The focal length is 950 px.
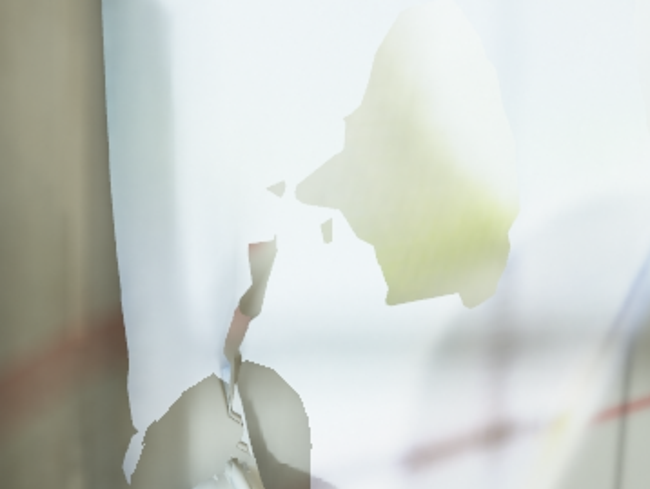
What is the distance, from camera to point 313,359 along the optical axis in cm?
9.5

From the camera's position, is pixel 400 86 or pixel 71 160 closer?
pixel 71 160

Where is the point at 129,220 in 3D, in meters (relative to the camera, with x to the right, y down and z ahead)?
(-0.017, -0.002, 0.080)

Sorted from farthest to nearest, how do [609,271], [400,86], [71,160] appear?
[609,271]
[400,86]
[71,160]

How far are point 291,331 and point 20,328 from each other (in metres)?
0.031

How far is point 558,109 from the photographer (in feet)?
0.354

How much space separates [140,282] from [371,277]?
0.085 feet

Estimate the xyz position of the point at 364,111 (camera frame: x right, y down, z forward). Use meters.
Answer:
(0.004, -0.013, 0.092)

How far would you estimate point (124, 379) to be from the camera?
3.24 inches

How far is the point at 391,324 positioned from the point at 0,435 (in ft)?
0.148

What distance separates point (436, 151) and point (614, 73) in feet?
0.091

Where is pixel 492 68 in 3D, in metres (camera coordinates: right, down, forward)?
(0.018, -0.018, 0.101)

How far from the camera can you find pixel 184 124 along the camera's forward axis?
0.081 metres

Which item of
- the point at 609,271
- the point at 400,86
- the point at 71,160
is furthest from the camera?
the point at 609,271

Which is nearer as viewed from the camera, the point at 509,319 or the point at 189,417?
the point at 189,417

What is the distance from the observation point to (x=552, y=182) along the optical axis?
109mm

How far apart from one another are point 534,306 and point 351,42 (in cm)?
4.0

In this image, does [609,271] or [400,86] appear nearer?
[400,86]

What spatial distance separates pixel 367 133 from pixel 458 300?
2.3cm

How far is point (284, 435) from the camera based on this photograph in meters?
0.095

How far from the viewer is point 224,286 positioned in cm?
8.6

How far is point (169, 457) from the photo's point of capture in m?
0.086

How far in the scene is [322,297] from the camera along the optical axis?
9.4cm
